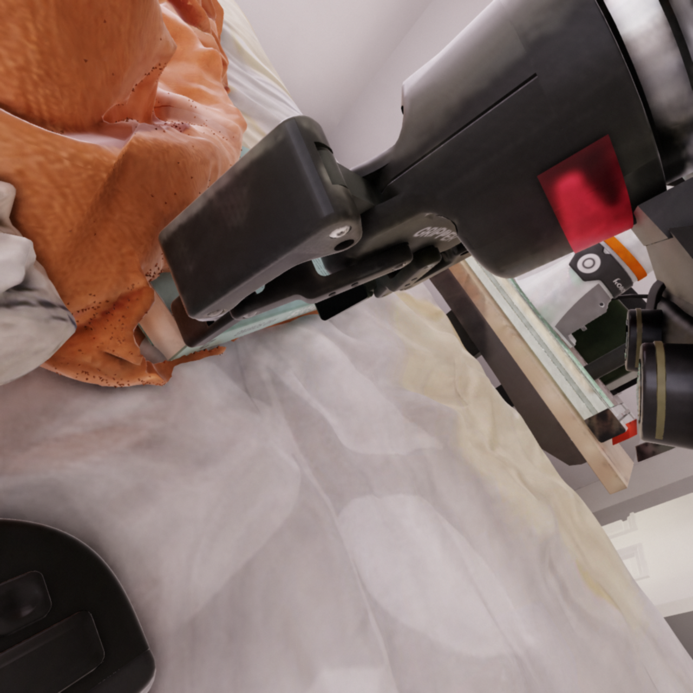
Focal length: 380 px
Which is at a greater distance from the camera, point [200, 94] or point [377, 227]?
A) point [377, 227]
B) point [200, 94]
B
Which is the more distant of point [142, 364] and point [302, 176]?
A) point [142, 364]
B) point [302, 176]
A
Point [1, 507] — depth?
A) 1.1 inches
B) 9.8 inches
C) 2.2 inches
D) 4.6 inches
D
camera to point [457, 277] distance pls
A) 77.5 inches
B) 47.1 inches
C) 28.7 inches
C
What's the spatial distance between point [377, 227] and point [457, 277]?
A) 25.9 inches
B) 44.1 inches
A
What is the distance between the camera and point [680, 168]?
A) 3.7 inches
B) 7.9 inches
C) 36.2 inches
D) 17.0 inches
A
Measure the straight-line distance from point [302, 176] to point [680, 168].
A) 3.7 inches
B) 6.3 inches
A
